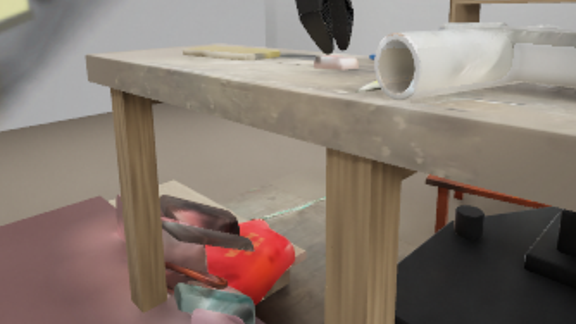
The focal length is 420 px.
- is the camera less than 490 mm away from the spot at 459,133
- Yes
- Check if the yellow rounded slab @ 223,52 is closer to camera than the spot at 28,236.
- Yes
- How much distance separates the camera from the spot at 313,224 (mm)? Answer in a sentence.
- In camera coordinates, the spot at 313,224 has a depth of 1526 mm.
